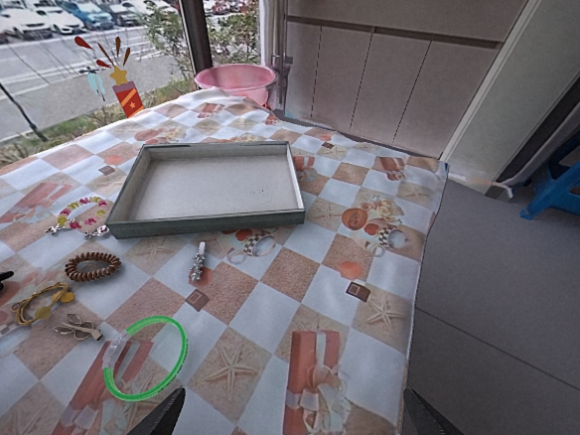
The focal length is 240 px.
Say whether the yellow hair tie at column 40, row 315 is located less than 660 millimetres from the camera that shot this. True or false?

True

Find the depth of the brown coil hair tie at column 113, row 262.

About 331 millimetres.

Depth of the grey green tray at column 242, row 189 from the viewer?

It's 465 millimetres away.

If I'm looking through this camera, how far away is the green bangle at column 108, row 368?

Maybe 250 millimetres.

Which of these is closer to the viewer: the spot at column 377, row 69 or the spot at column 427, row 272?

Going with the spot at column 427, row 272.

Camera distance of the spot at column 540, row 306?

897 millimetres or so.

Distance of the green bangle at column 108, row 368 relative to the brown coil hair tie at column 113, row 262?

I get 135 millimetres.

